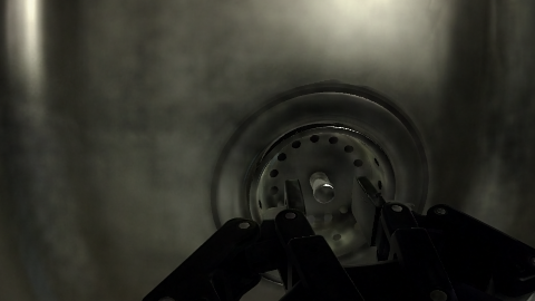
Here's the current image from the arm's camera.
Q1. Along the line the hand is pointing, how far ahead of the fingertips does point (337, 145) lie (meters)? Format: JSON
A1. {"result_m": 0.024}

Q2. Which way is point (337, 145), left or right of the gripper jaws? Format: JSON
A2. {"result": "right"}

